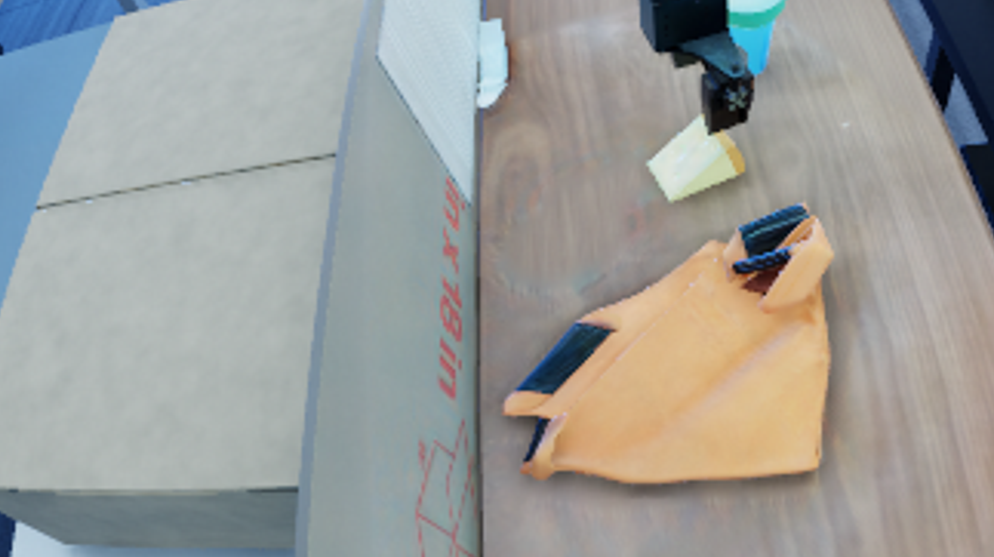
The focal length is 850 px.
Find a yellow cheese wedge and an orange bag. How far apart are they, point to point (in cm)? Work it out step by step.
Yellow cheese wedge: pixel (681, 161), depth ≈ 56.6 cm
Orange bag: pixel (733, 383), depth ≈ 46.6 cm
Gap in the image plane ≈ 13.3 cm
Depth gap = 56.6 - 46.6 = 10.0 cm
Total distance = √(gap in the image plane² + depth gap²) = √(13.3² + 10.0²) = 16.6 cm
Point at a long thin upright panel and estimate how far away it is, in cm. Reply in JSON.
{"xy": [386, 450], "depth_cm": 37.2}
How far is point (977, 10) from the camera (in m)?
0.68
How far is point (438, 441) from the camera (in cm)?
43.3
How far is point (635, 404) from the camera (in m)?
0.47
